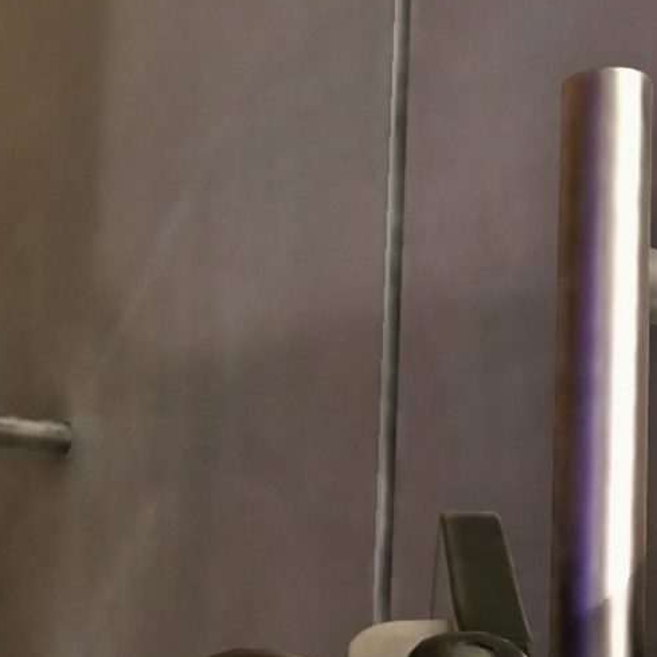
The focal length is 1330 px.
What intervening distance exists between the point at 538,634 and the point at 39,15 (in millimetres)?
298

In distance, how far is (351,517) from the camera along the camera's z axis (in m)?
0.261

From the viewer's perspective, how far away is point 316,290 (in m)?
0.284

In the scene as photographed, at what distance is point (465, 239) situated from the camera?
0.247 meters

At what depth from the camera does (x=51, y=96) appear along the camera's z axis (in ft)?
1.382

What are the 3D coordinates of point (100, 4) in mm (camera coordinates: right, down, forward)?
(-66, -94, 400)

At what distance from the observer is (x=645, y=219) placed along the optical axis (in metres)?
0.173

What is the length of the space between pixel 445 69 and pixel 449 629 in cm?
14.6

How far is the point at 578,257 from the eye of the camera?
0.172m

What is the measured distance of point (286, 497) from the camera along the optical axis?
281 mm

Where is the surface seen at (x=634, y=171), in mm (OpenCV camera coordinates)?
(39, -20, 173)

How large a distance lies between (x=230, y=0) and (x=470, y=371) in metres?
0.138

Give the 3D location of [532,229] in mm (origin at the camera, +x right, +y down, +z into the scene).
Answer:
(35, -17, 232)

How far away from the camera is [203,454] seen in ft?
1.024

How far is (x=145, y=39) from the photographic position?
0.371m
